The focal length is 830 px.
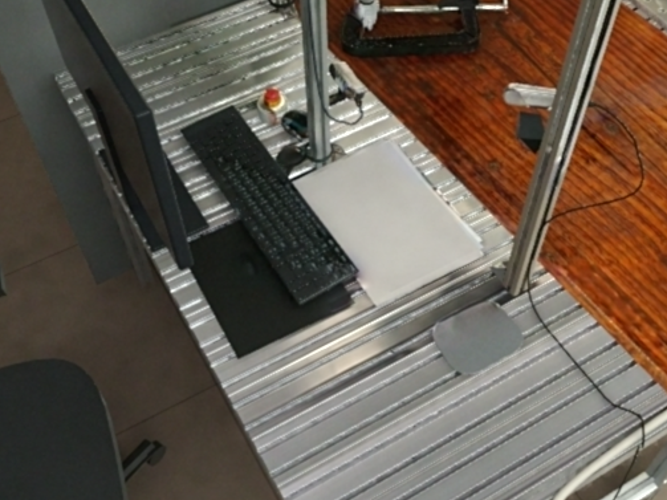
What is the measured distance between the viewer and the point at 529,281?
1343mm

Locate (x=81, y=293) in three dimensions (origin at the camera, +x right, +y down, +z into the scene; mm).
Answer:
(-687, 119, 2267)

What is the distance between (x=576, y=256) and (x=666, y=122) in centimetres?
38.1

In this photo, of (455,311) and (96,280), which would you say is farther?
(96,280)

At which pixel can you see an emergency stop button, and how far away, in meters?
(275, 108), 1.564 meters

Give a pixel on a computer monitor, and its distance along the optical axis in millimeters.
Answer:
(118, 110), 1092 millimeters

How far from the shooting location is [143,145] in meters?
1.030

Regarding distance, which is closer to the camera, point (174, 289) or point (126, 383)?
point (174, 289)

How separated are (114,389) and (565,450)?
126.3cm

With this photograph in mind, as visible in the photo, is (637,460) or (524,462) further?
(637,460)

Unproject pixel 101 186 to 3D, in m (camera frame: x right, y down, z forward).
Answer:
(-0.566, -0.156, 2.022)

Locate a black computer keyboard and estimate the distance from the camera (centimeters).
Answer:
[245, 175], 148.6 centimeters

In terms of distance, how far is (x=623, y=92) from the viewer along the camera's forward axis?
162.0 cm

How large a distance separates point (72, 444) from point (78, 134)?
2.366ft

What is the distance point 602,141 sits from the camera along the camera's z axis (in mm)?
1545

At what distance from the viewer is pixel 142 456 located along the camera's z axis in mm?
1893

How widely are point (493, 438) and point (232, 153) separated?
2.254ft

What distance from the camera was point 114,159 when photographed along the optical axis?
135.3cm

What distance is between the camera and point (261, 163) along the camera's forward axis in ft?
4.901

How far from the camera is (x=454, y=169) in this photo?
4.961 feet

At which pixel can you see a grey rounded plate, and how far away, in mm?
[464,348], 1293 mm
